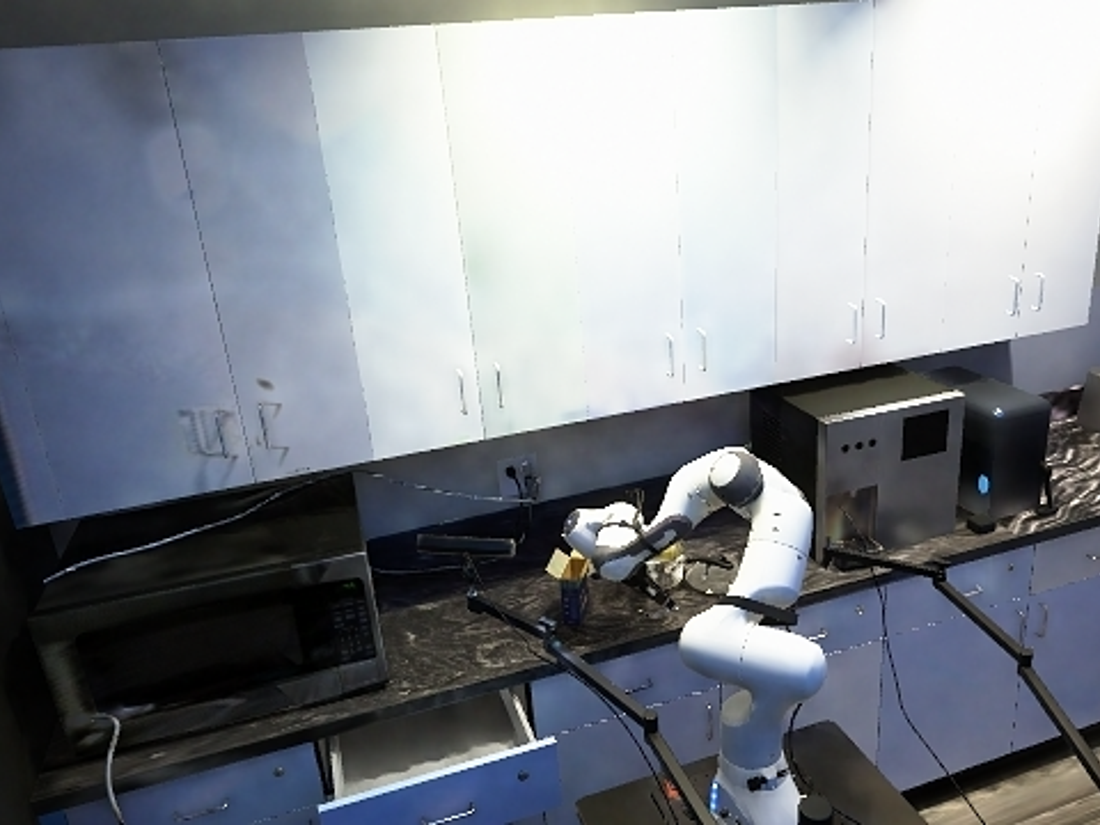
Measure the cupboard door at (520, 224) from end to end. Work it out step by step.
True size ≈ 91.1 cm
Edges: (496, 21), (545, 428)
Size in pixels = √((545 − 496)² + (428 − 21)²) = 410 px
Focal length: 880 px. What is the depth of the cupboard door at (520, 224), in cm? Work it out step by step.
Depth = focal length × true size ÷ size in pixels = 880 × 91.1 ÷ 410 = 195.5 cm
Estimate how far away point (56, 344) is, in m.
1.755
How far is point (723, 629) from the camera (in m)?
1.513
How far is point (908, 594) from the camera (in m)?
2.346
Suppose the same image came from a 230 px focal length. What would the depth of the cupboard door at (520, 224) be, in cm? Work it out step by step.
Depth = focal length × true size ÷ size in pixels = 230 × 91.1 ÷ 410 = 51.1 cm
